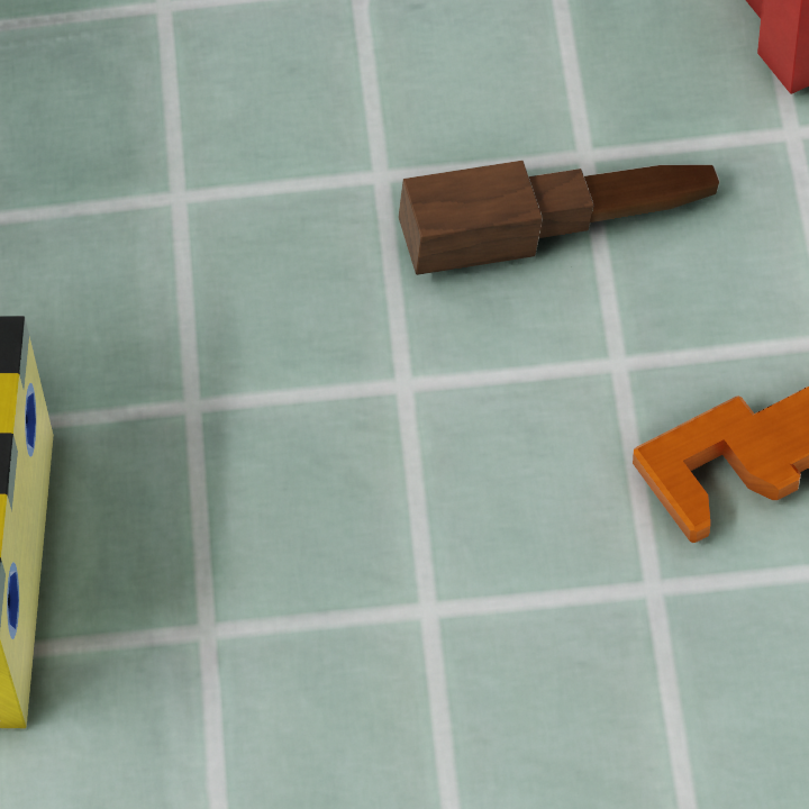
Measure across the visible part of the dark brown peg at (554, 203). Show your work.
True size ≈ 6.1 cm
Edges: (401, 228), (718, 178)
Apparent size = √((718 − 401)² + (228 − 178)²) = 321 px
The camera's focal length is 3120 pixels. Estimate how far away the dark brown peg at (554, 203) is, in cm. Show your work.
Distance from the camera = focal length × true size ÷ apparent size = 3120 × 6.1 ÷ 321 = 59.3 cm
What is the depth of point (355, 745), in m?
0.53
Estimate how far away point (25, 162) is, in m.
0.61
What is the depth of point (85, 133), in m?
0.61
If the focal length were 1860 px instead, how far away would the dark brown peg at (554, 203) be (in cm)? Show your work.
Distance from the camera = focal length × true size ÷ apparent size = 1860 × 6.1 ÷ 321 = 35.3 cm
